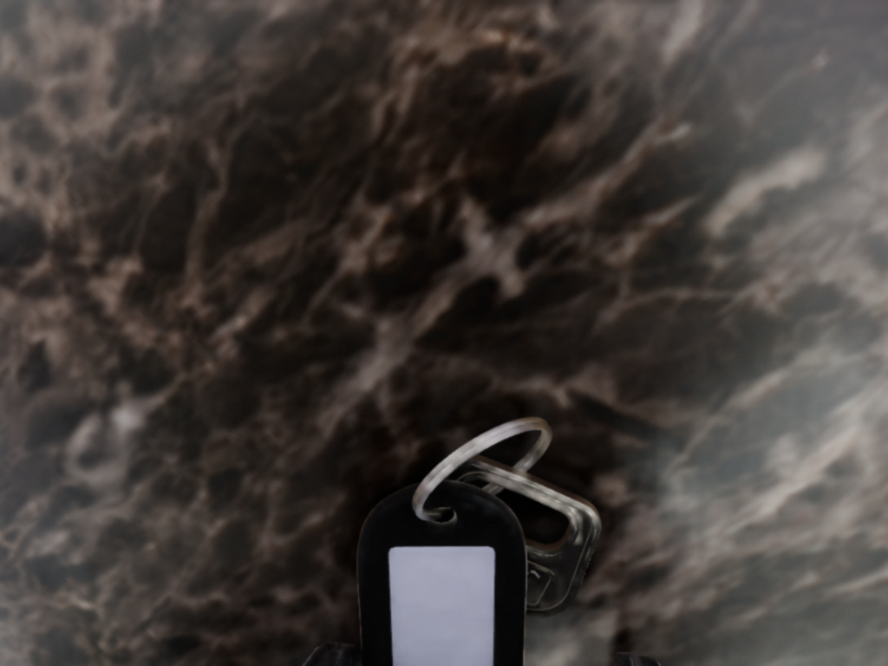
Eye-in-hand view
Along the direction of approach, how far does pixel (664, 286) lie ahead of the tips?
Roughly 16mm.
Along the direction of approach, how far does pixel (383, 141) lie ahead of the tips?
Roughly 19mm.
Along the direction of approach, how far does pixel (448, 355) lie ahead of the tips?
Roughly 14mm.
